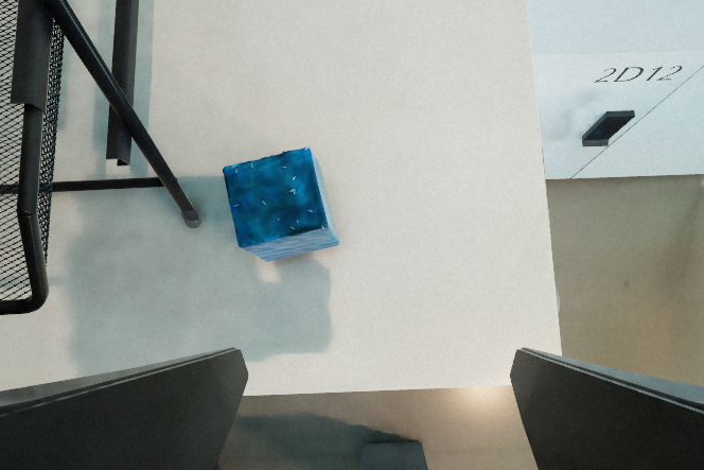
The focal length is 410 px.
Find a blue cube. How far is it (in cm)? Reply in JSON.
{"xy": [293, 223], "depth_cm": 26.3}
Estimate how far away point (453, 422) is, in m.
1.03
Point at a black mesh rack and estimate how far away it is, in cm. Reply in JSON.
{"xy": [39, 25], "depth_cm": 18.9}
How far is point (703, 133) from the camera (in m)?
0.86
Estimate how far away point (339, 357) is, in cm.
31.0
